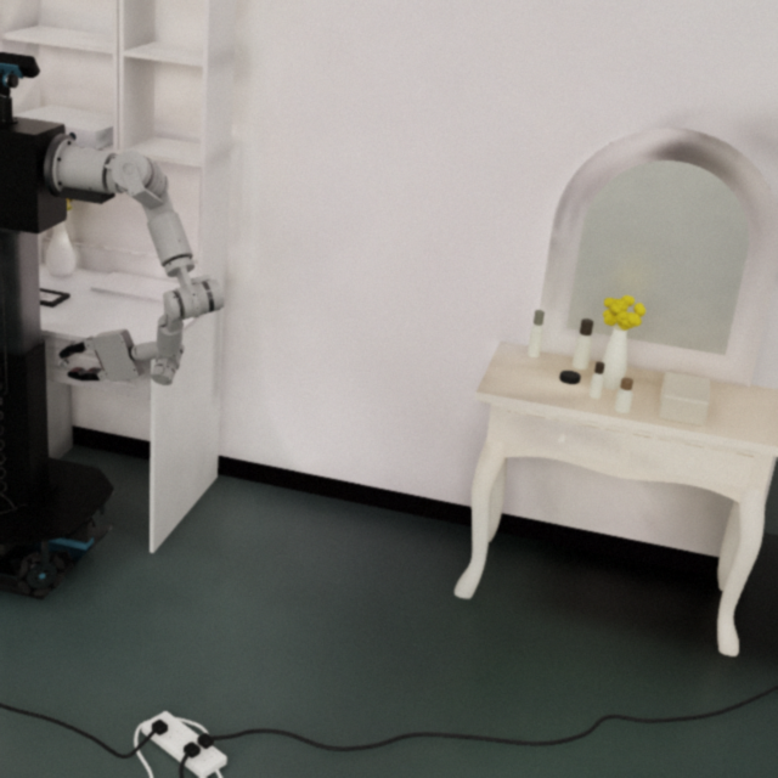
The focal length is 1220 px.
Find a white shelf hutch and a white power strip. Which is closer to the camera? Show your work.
White shelf hutch: at (128, 96), depth ≈ 395.2 cm
White power strip: at (206, 759), depth ≈ 320.1 cm
Depths: 320.1 < 395.2
Closer to the camera: white power strip
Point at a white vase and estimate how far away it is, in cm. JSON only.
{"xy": [58, 247], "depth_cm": 430.4}
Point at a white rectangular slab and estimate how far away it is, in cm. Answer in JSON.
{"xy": [130, 285], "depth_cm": 430.0}
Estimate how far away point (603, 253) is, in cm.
394.0
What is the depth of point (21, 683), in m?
3.458
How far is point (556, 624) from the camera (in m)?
3.963
